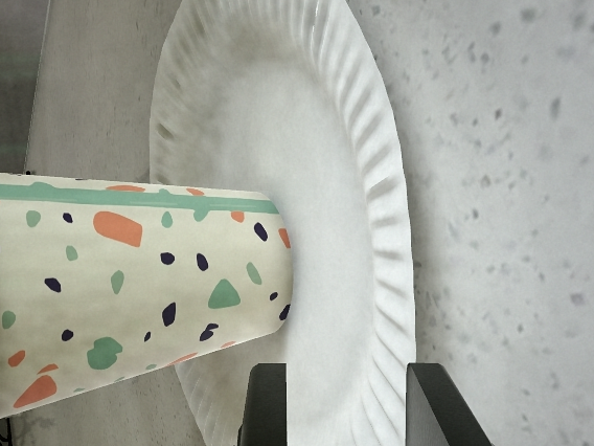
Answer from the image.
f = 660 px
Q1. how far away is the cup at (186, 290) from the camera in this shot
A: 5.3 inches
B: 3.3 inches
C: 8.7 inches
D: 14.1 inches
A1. C: 8.7 inches

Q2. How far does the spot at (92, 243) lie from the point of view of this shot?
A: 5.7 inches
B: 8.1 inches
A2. B: 8.1 inches

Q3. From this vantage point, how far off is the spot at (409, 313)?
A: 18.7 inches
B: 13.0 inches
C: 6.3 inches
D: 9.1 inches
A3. C: 6.3 inches

